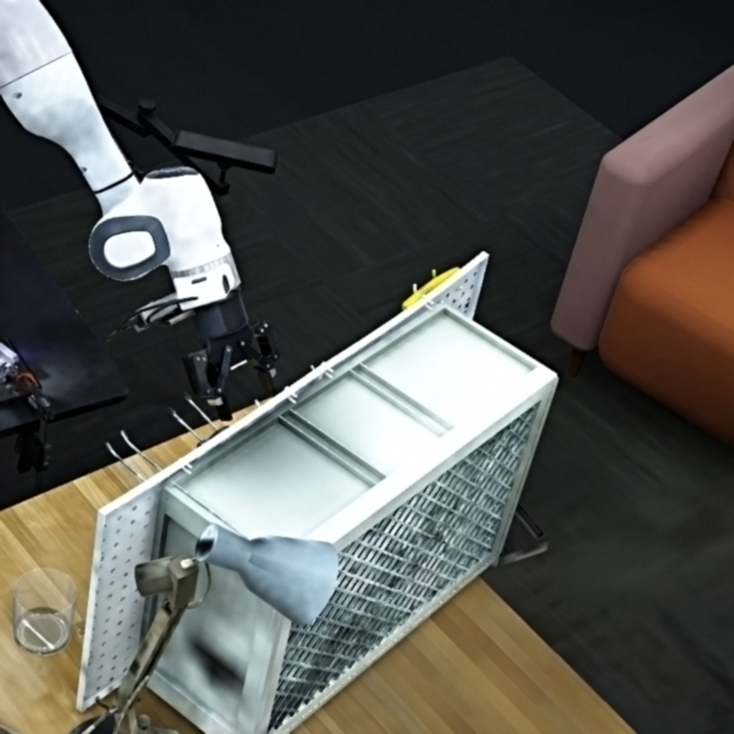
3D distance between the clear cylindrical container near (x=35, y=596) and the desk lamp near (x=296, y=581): 2.0 ft
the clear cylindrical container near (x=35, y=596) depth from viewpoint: 8.0 ft
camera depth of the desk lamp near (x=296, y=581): 6.5 ft
